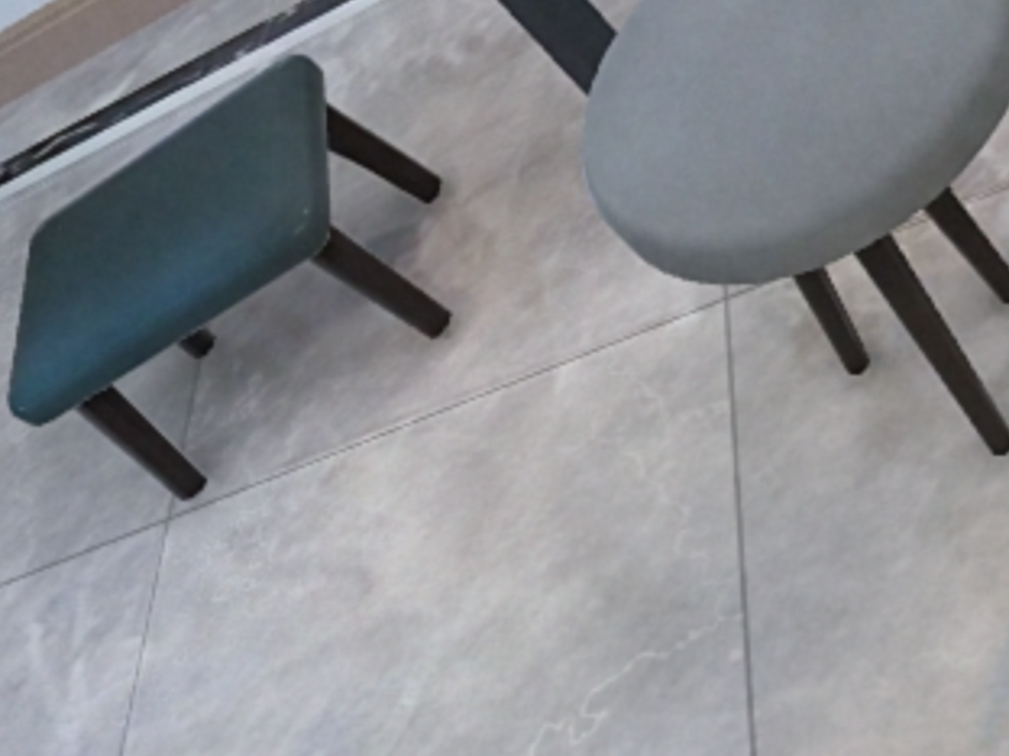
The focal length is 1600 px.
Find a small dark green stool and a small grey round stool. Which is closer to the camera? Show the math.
Small dark green stool: pixel (169, 276), depth ~ 134.0 cm
Small grey round stool: pixel (816, 37), depth ~ 89.6 cm
Comparison: 89.6 < 134.0
Answer: small grey round stool
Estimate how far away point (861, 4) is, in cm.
89.1
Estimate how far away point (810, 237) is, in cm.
83.6
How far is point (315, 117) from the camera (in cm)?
138.6
